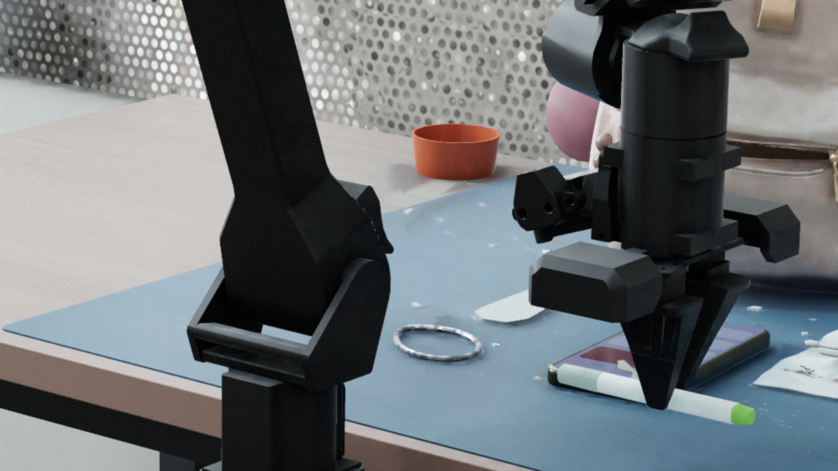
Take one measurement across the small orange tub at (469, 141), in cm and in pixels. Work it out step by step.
Actual span ~ 6.3 cm
Edges: (414, 152), (497, 152)
Span in pixels = 497 - 414 = 83 px
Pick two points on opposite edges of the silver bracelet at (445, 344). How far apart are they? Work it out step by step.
Actual span ~ 5.7 cm
Edges: (392, 339), (481, 348)
Span in pixels = sqrt((481 - 392)**2 + (348 - 339)**2) = 89 px
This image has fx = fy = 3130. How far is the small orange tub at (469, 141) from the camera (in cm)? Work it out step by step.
Depth = focal length * actual span / span in pixels = 3130 * 6.3 / 83 = 237.6 cm
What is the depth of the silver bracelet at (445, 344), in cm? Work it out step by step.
Depth = focal length * actual span / span in pixels = 3130 * 5.7 / 89 = 200.5 cm
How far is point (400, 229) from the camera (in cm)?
222.8
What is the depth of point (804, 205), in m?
2.04
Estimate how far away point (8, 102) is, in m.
2.80
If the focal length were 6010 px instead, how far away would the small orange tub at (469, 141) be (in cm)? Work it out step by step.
Depth = focal length * actual span / span in pixels = 6010 * 6.3 / 83 = 456.2 cm
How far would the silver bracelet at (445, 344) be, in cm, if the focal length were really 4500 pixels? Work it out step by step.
Depth = focal length * actual span / span in pixels = 4500 * 5.7 / 89 = 288.2 cm
